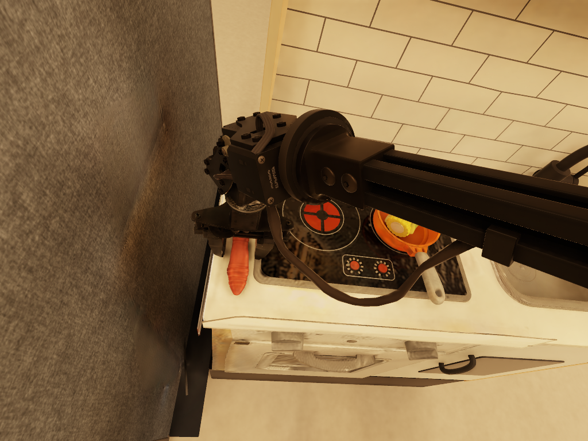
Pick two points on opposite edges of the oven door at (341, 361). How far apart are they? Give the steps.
True size ≈ 32.4 cm
Endpoints: (226, 355), (407, 365)
Apparent size = √((407 - 226)² + (365 - 355)²) = 181 px
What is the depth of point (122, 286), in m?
0.454
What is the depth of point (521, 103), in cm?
41.3
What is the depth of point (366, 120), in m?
0.441
